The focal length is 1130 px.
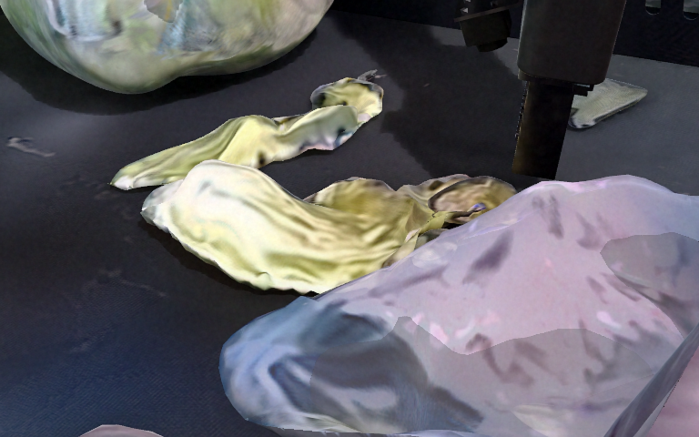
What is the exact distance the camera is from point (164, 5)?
69.5 cm

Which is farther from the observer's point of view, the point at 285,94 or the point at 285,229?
the point at 285,94

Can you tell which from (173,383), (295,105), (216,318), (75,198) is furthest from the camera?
(295,105)

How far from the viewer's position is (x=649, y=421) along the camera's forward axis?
24.0 cm

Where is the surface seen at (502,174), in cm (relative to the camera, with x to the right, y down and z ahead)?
(8.8, -2.5, 64.6)

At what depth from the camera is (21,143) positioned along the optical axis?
72.6 cm

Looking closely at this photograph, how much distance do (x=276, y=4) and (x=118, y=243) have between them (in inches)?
8.68

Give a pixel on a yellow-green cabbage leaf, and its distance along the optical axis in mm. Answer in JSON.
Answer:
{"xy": [259, 139], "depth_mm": 686}

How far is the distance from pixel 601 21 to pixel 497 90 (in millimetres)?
233

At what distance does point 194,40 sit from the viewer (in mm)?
709

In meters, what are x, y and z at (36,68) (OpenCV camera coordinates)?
(-0.231, -0.111, 0.835)

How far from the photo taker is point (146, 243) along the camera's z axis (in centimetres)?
60.7

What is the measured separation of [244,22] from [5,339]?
0.916ft

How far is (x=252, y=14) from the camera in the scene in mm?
729

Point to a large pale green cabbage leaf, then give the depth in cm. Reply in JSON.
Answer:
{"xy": [269, 243], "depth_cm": 57.0}

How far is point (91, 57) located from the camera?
702mm

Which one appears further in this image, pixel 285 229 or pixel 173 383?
pixel 285 229

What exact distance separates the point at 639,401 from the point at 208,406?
24.0 centimetres

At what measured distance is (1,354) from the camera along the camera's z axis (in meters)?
0.528
